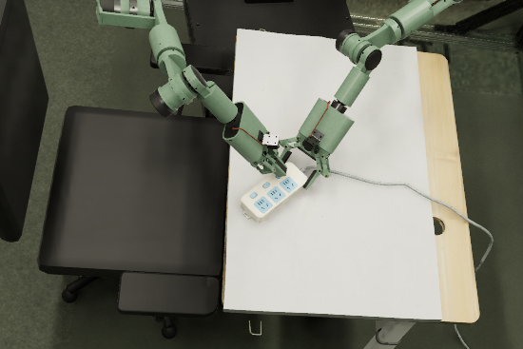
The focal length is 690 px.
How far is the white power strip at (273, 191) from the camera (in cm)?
164.7
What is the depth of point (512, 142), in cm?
265.5
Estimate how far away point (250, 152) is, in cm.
147.2
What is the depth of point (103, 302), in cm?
209.6
